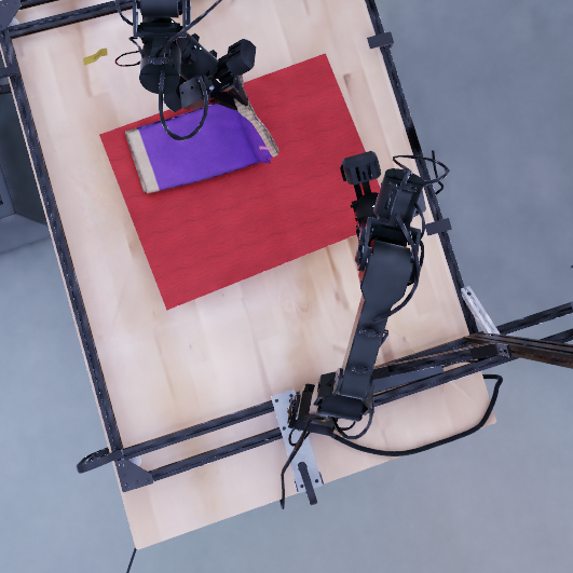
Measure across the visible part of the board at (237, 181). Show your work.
Real span ~ 47.0 cm
Edge pixels: (132, 222), (359, 135)
Span in pixels = sqrt((359 - 132)**2 + (222 - 135)**2) = 243 px
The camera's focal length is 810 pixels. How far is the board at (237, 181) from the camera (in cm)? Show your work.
Depth = focal length * real span / span in pixels = 810 * 47.0 / 243 = 156.7 cm
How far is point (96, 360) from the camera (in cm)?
154.9
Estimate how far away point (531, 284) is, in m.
2.546
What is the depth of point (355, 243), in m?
1.656
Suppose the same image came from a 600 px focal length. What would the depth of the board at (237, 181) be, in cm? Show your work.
Depth = focal length * real span / span in pixels = 600 * 47.0 / 243 = 116.0 cm
